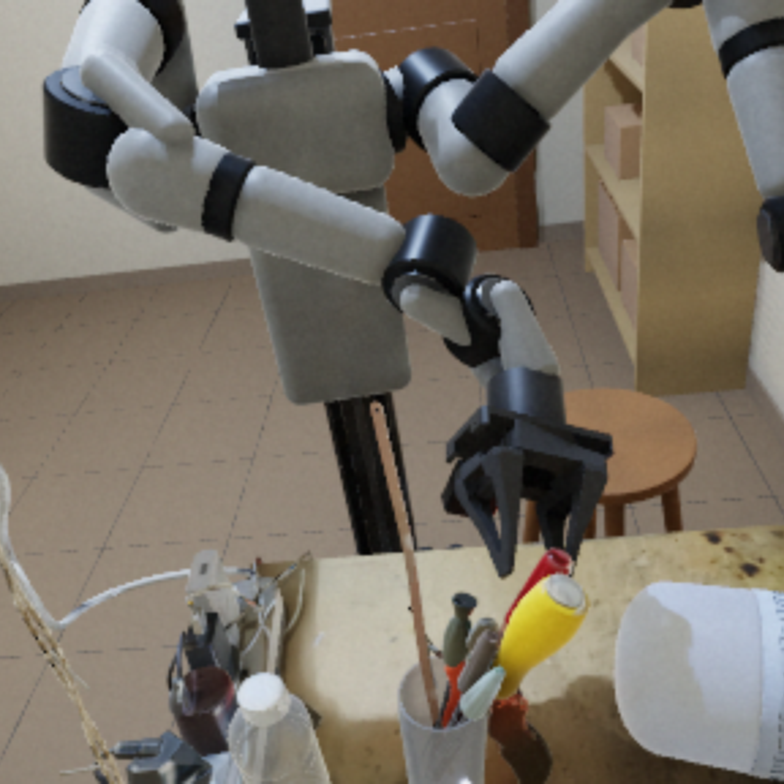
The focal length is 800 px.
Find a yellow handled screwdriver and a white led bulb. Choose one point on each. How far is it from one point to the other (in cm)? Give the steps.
Yellow handled screwdriver: pixel (564, 608), depth ≈ 45.3 cm
White led bulb: pixel (681, 662), depth ≈ 54.6 cm
Gap across the image ≈ 11.7 cm
Depth gap = 54.6 - 45.3 = 9.3 cm
Straight-line distance = √(gap across the image² + depth gap²) = √(11.7² + 9.3²) = 14.9 cm
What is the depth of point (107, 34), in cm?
68.4
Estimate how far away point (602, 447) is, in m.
0.557
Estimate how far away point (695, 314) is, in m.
2.145
